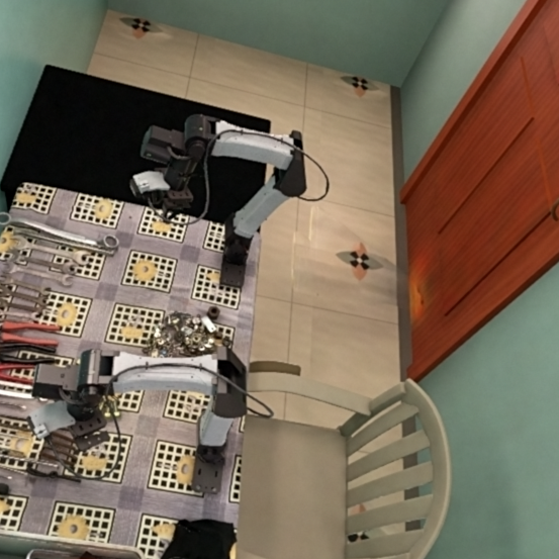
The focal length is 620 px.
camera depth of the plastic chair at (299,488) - 1.73 m
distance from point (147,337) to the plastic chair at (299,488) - 0.62 m
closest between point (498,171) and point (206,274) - point (206,274)
